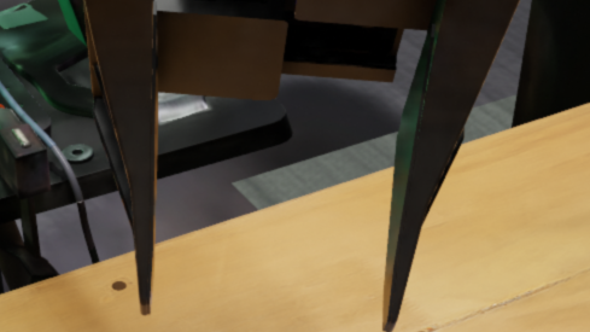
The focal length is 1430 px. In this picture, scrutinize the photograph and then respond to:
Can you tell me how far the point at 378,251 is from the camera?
31.26 inches

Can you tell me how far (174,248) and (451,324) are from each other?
6.43 inches

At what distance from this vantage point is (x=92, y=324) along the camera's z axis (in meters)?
0.738

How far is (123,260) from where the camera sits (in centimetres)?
78.6

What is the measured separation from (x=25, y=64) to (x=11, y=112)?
0.452 ft

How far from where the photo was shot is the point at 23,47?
3.339ft

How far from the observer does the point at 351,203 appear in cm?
83.5

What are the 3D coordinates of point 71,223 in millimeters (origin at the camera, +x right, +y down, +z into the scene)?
(-367, 95, 2338)

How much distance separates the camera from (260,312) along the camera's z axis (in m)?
0.747

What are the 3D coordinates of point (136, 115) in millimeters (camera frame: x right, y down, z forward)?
(-46, -15, 415)

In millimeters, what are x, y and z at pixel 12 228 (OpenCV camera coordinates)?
(-181, 40, 911)

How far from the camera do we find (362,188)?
33.40 inches

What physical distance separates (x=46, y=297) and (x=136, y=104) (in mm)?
365

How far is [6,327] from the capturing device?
735 mm

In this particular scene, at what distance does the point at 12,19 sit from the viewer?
1.054 metres
